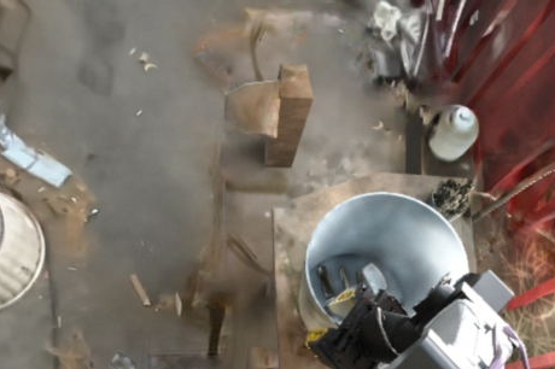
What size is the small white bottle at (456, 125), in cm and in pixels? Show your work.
True size ≈ 12.6 cm
Endpoints: (431, 151), (471, 111)
Size in the image = √((471 − 431)² + (151 − 111)²) = 57 px
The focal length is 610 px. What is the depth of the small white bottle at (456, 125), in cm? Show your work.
Distance = focal length × true size / size in the image = 610 × 12.6 / 57 = 134.8 cm
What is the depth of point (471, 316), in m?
0.495
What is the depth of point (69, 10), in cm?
158.0
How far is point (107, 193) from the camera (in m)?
1.449
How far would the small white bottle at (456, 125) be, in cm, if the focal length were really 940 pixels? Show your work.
Distance = focal length × true size / size in the image = 940 × 12.6 / 57 = 207.8 cm
